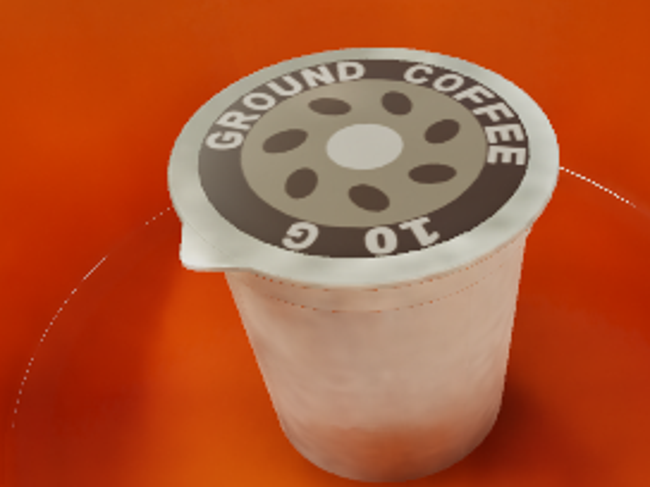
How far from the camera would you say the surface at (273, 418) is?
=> around 161 millimetres
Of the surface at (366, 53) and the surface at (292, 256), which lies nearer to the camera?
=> the surface at (292, 256)
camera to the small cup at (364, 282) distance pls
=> around 113 millimetres
